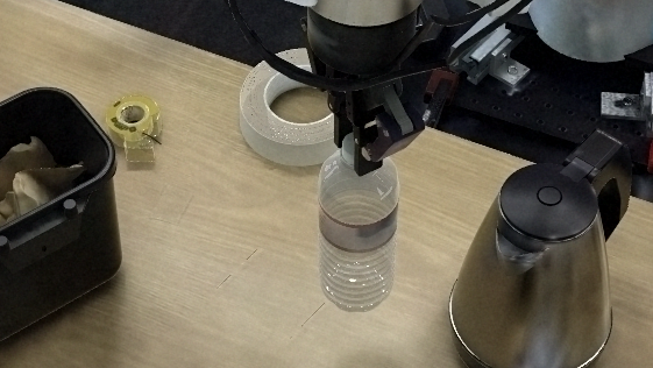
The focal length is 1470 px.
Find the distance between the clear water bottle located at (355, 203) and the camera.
1.12 m
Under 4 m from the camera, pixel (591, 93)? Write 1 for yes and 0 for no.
1
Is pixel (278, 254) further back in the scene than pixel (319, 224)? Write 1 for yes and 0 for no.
1
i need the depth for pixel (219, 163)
1.44 m
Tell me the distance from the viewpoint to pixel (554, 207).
1.16 m
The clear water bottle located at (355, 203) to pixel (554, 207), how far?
0.16 m
